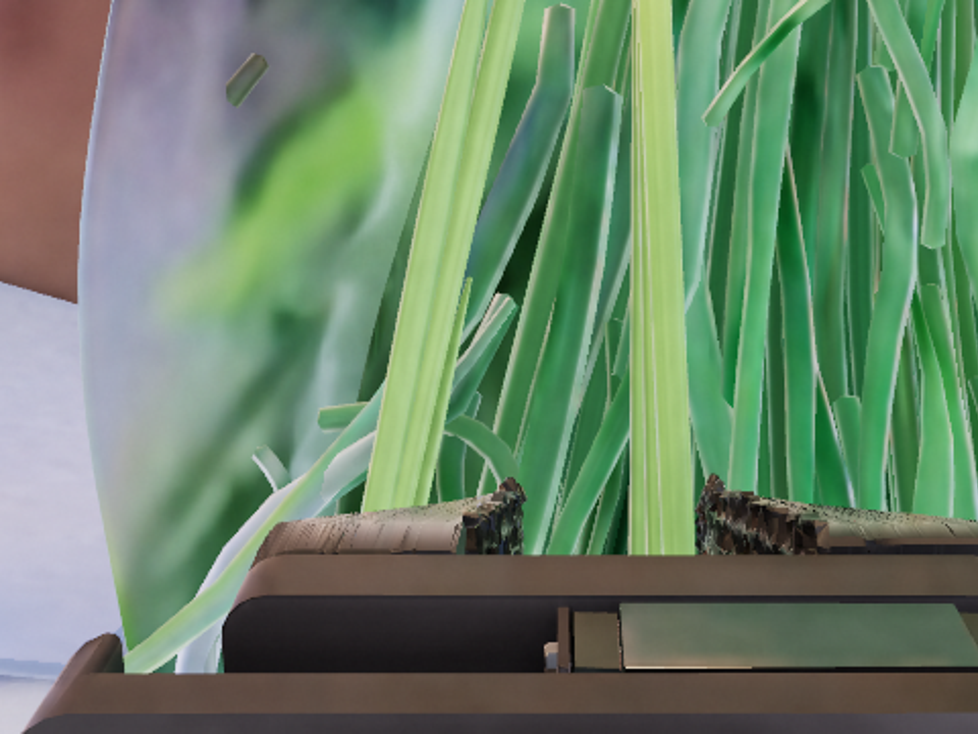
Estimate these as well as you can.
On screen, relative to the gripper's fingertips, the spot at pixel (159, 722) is lower.
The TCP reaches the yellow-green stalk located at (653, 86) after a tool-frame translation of 0.007 m right, 0.063 m up and 0.034 m forward.
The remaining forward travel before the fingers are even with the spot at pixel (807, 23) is 0.066 m.
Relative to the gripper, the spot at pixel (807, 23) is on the right.
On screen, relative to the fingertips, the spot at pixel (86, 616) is lower.
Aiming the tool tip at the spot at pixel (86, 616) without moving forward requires 0.177 m left and 0.149 m down.
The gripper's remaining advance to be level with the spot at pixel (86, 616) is 0.248 m.
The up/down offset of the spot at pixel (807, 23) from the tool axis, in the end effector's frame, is 0.071 m up.
